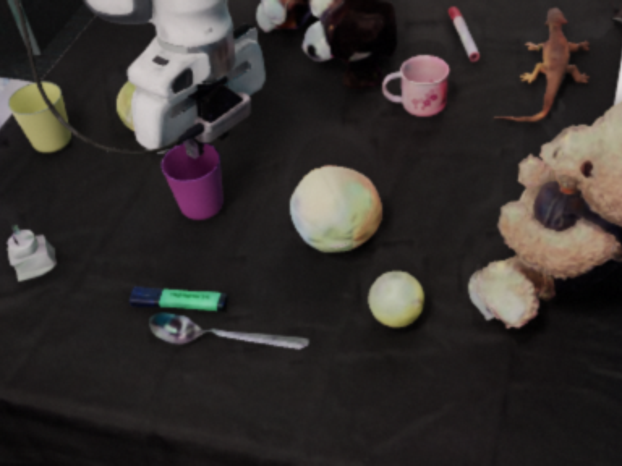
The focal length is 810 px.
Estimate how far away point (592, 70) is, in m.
1.239
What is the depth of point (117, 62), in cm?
135.9
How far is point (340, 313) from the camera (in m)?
0.963
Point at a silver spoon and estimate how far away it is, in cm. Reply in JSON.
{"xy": [174, 322], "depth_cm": 96.2}
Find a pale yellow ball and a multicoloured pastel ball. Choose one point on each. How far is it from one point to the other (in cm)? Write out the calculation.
Pale yellow ball: at (392, 308), depth ≈ 90.0 cm
Multicoloured pastel ball: at (345, 211), depth ≈ 95.7 cm
Offset in the image plane ≈ 12.0 cm
Depth offset = 95.7 - 90.0 = 5.7 cm
Straight-line distance = √(offset in the image plane² + depth offset²) = √(12.0² + 5.7²) = 13.3 cm
